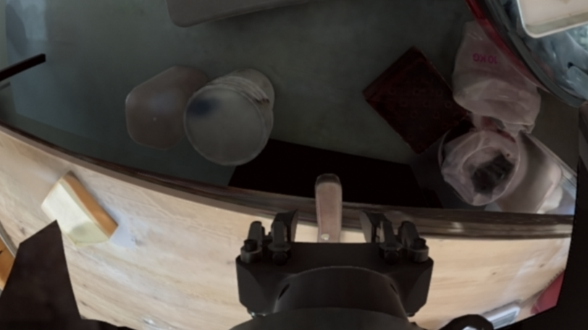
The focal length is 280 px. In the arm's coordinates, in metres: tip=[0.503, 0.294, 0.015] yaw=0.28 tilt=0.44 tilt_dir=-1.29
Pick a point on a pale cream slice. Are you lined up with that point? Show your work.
Pale cream slice: at (78, 213)
Going straight down, the gripper lands at: (328, 210)
Error right in the picture ≈ -0.299 m
Error up in the picture ≈ -0.035 m
Picture right, in the arm's axes = (cos(yaw), sin(yaw)) = (cos(0.28), sin(0.28)) = (0.961, 0.276)
Picture up, in the arm's axes = (-sin(yaw), cos(yaw)) = (-0.276, 0.961)
Move = error right × picture right + error up × picture up = -0.299 × (0.961, 0.276) + (-0.035) × (-0.276, 0.961) = (-0.278, -0.116) m
New position = tip + move = (0.503, 0.294) + (-0.278, -0.116) = (0.225, 0.178) m
Distance to move = √((-0.278)² + (-0.116)²) = 0.301 m
Lined up (within 0.02 m)? 0.301 ≥ 0.02, so no
